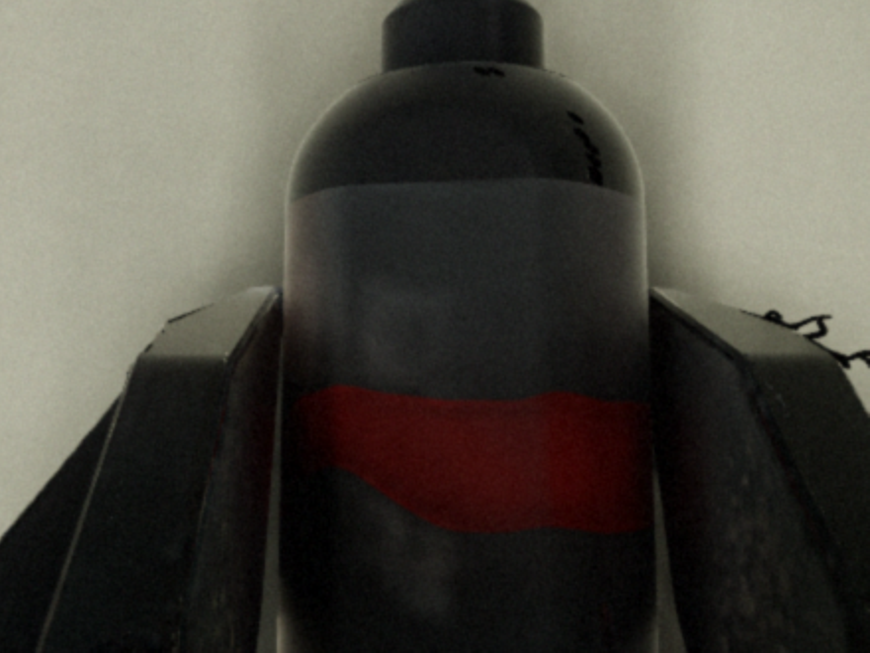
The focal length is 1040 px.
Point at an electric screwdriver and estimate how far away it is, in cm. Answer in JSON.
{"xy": [517, 511], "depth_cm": 8.1}
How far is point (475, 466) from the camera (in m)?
0.082
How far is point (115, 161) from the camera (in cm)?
12.7
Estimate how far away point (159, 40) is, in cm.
12.9
